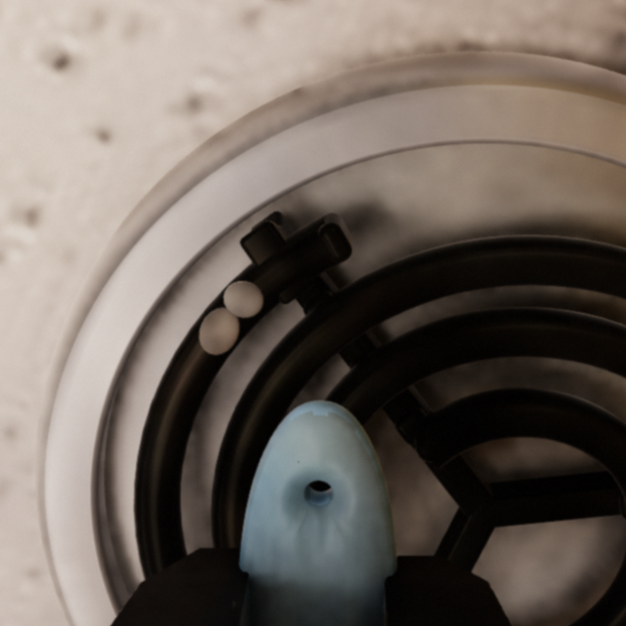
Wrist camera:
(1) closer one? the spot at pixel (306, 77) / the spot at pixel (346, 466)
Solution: The spot at pixel (346, 466).
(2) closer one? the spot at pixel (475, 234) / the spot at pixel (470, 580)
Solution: The spot at pixel (470, 580).
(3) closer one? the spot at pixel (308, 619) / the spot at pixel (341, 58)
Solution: The spot at pixel (308, 619).
